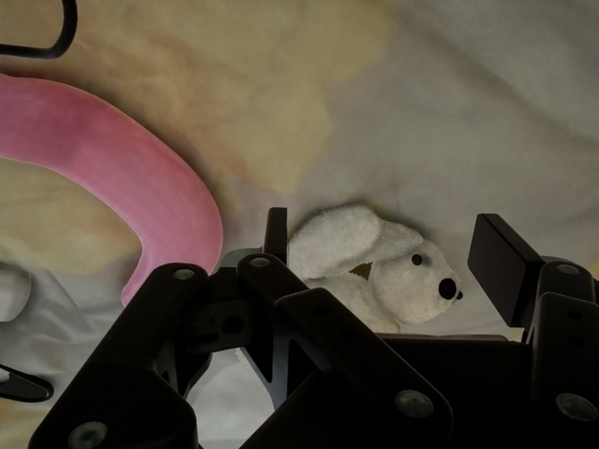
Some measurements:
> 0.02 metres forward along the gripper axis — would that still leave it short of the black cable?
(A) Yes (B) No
(B) No
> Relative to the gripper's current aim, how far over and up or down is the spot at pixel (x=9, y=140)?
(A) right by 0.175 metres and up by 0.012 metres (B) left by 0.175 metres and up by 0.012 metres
(B) left by 0.175 metres and up by 0.012 metres
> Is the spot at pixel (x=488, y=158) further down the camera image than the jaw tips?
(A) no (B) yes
(A) no
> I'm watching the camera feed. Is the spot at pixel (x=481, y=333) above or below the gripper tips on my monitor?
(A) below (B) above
(A) below
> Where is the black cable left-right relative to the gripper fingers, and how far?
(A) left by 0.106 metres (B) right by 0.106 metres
(A) left by 0.106 metres
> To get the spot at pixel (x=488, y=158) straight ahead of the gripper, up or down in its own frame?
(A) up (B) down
(B) down
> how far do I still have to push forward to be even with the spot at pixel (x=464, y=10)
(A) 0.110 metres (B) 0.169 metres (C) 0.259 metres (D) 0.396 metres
(A) 0.110 metres
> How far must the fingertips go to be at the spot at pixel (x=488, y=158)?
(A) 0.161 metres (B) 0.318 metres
(A) 0.161 metres
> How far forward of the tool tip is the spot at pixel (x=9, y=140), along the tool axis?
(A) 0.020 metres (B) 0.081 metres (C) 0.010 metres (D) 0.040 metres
(B) 0.081 metres
